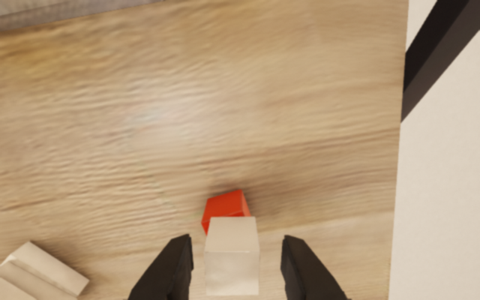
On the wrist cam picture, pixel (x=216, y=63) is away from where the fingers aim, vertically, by 107 millimeters up.
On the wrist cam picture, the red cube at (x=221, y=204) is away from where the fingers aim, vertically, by 11 millimeters up.
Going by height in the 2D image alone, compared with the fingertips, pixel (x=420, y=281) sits lower.
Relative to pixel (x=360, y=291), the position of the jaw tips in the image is higher.
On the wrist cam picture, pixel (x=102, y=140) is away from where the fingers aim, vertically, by 55 millimeters up.
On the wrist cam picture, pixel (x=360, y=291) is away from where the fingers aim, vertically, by 95 millimeters down.
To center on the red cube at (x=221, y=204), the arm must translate left.
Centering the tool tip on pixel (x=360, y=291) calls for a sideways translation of 117 millimeters to the right.
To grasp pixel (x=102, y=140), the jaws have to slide left.
